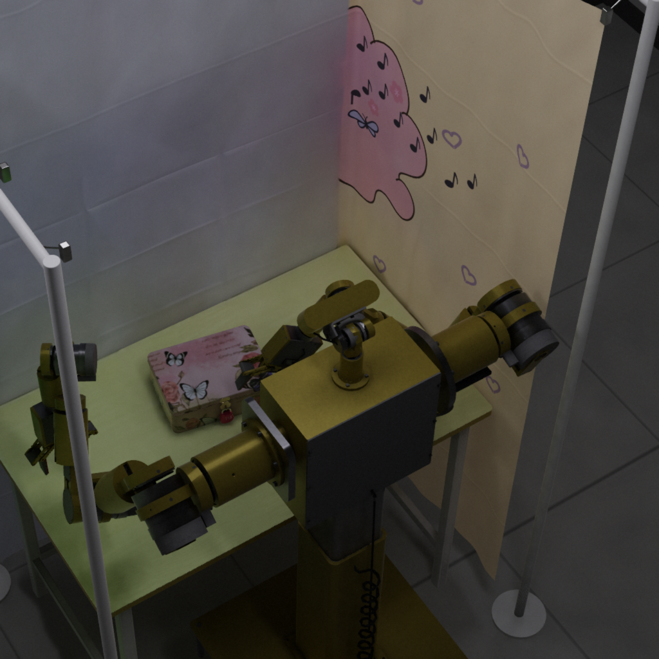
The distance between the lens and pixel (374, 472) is 3.19 m.
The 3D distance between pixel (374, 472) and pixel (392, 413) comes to 0.17 m.
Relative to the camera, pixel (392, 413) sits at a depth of 3.08 m.
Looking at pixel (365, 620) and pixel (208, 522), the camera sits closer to pixel (208, 522).
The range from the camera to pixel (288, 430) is 3.03 m.
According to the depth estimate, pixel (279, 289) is 3.96 m from the camera.
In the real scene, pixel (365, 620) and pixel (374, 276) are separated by 0.84 m, point to point.
